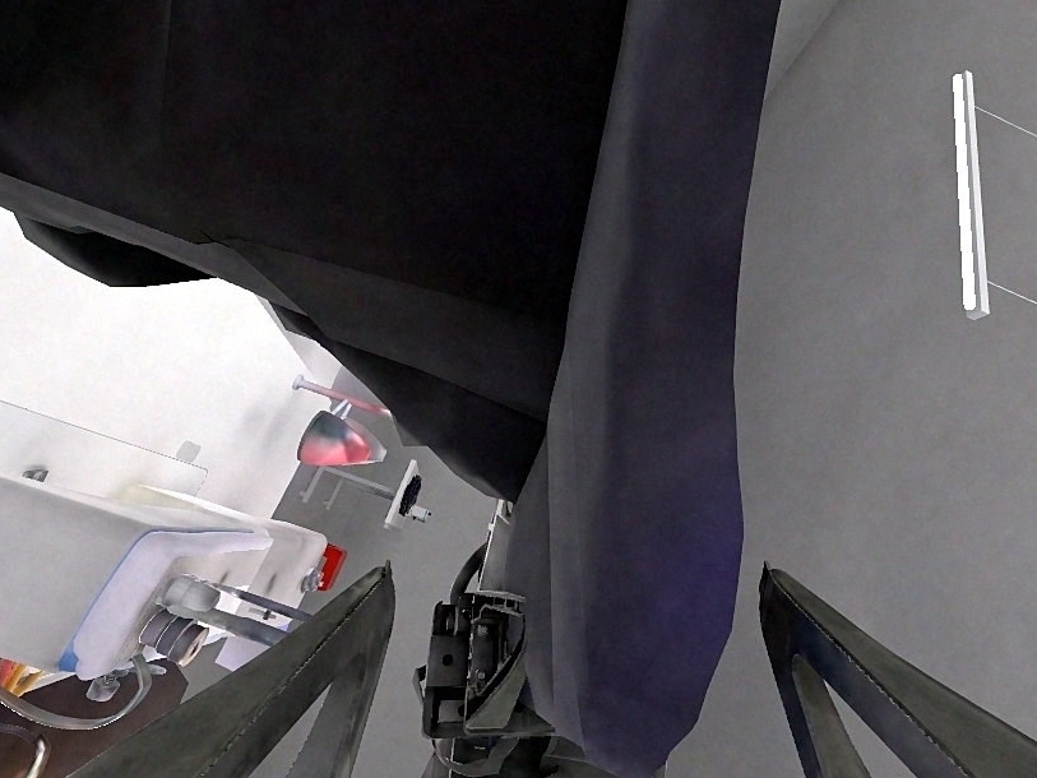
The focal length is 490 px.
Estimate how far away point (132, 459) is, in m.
0.589
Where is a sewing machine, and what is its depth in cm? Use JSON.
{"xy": [33, 584], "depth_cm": 28.1}
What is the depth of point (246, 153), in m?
0.138
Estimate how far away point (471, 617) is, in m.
0.278
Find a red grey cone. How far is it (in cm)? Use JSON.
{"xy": [345, 444], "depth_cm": 83.1}
